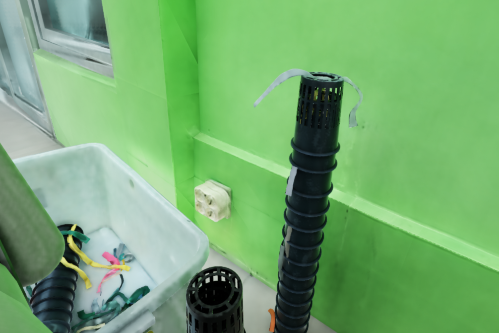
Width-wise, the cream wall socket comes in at 98 millimetres.
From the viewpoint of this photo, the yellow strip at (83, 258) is 733 millimetres away.
